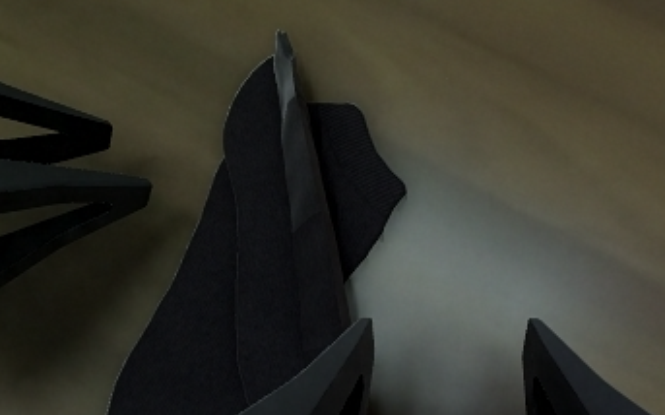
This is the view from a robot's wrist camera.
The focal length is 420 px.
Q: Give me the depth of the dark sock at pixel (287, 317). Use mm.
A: about 185 mm
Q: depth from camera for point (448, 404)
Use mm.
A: about 166 mm
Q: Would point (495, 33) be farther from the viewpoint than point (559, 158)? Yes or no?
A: yes
